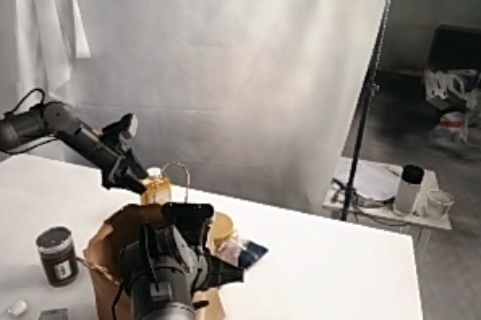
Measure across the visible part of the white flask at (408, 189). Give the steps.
True size ≈ 17.9 cm
Opposite edges: (402, 213), (415, 166)
Apparent size = √((415 − 402)² + (213 − 166)²) = 49 px
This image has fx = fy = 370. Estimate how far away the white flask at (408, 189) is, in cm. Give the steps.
Depth = focal length × true size / apparent size = 370 × 17.9 / 49 = 135.2 cm
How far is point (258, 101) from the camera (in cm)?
138.8
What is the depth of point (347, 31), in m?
1.17
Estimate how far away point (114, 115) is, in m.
1.60
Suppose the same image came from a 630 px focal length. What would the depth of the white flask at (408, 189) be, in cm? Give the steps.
Depth = focal length × true size / apparent size = 630 × 17.9 / 49 = 230.1 cm
